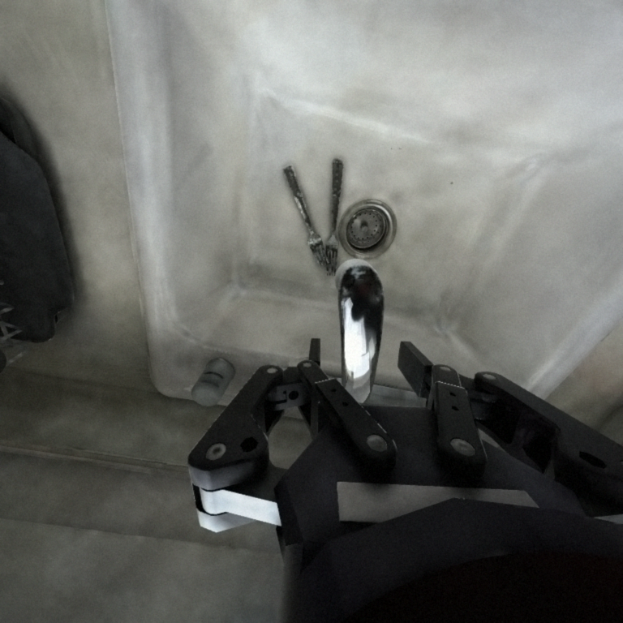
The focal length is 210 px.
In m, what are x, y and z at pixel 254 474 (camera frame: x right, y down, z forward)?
(-0.017, 0.049, 0.065)

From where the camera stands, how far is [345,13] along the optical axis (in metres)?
0.205

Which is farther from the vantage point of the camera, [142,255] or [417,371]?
[142,255]

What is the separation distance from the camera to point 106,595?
8.03 inches

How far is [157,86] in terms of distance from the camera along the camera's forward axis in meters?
0.195

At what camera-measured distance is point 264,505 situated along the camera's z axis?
0.061m

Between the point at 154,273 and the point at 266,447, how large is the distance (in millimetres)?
280

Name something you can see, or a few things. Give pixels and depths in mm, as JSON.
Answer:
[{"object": "chrome faucet spout", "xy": [362, 363], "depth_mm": 144}, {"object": "grey air gap cap", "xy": [219, 371], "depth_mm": 306}, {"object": "fork", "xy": [314, 240], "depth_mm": 433}, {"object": "sink strainer", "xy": [362, 232], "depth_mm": 467}]

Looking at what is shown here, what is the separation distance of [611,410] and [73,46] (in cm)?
84.7

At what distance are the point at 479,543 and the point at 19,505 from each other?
0.478m

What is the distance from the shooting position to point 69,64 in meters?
0.198

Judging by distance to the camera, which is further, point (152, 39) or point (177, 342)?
point (177, 342)

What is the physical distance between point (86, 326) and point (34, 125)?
0.242 meters

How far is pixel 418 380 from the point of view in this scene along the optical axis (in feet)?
0.422

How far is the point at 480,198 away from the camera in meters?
0.392

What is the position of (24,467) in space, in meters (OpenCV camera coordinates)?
(-0.382, 0.208, 0.285)

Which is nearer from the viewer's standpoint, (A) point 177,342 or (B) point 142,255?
(B) point 142,255

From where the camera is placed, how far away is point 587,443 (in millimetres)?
70
